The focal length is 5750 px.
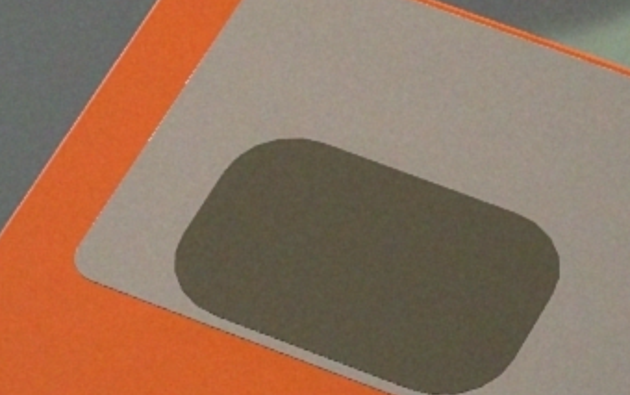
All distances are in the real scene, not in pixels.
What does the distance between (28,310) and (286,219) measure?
0.043 meters

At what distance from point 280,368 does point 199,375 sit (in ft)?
0.042

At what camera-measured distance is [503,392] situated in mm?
884

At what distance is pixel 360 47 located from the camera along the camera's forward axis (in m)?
0.929

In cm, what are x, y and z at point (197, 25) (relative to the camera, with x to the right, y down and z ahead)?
(-1.9, -2.8, 93.4)

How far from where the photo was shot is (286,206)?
90.9 centimetres

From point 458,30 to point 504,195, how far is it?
3.5 cm

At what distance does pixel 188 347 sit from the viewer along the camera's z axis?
0.893 metres

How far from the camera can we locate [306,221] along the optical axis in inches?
35.70

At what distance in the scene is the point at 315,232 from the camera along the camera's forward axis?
90.5cm

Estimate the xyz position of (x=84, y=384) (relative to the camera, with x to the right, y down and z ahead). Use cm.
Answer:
(-3.6, 2.9, 88.9)

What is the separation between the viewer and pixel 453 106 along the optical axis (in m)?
0.920

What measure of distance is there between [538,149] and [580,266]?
0.080 ft

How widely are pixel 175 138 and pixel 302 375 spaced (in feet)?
0.171

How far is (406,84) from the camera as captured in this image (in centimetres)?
92.4

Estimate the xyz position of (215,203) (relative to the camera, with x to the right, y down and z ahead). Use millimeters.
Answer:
(-16, 1, 910)

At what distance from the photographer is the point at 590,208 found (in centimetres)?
90.6
